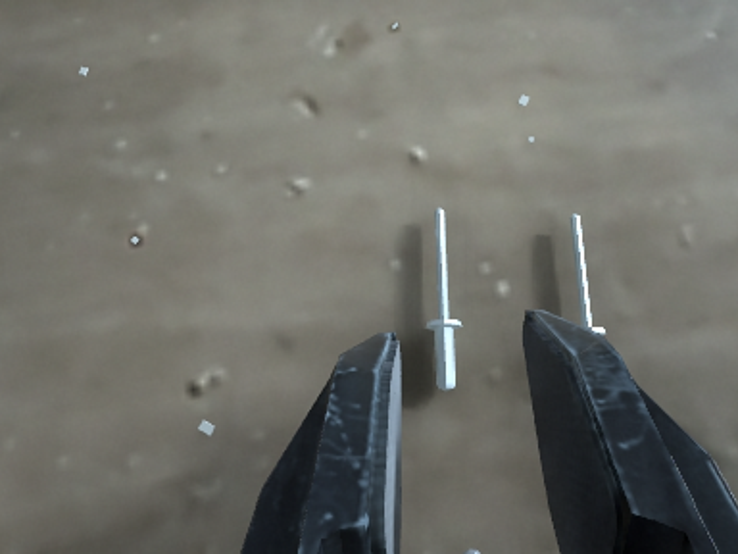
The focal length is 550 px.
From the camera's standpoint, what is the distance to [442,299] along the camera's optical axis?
0.382 ft

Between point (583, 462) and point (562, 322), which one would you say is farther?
point (562, 322)

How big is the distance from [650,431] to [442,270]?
0.064m

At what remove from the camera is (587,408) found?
6.3cm

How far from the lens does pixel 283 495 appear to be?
6.6cm

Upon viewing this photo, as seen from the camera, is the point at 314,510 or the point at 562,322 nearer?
the point at 314,510

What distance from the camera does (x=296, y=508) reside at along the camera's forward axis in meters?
0.064

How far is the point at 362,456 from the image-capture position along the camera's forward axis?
2.45 inches

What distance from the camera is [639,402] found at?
6.2 cm

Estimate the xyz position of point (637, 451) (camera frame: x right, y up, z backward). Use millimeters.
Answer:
(29, -19, -57)

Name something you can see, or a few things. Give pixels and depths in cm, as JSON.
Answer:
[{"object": "silver rivet", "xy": [441, 333], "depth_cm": 11.4}]

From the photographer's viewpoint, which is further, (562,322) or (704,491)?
(562,322)

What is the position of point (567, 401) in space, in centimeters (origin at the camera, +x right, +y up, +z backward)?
(2.6, -1.6, -6.9)

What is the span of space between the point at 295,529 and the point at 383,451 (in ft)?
0.042

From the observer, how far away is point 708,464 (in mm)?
61

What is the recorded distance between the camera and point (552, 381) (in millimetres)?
77
